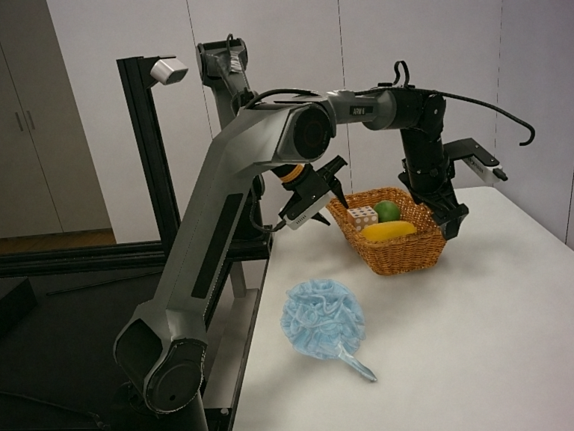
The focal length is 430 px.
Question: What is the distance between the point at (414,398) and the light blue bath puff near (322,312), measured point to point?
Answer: About 161 mm

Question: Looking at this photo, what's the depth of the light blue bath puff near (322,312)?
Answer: About 625 mm

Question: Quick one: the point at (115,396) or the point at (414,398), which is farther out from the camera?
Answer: The point at (414,398)

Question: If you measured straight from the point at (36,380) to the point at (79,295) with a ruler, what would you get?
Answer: About 275 mm

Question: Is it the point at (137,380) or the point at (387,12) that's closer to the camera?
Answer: The point at (137,380)

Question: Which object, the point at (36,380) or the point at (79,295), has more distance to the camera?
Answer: The point at (79,295)

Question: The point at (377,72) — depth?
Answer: About 1188 mm

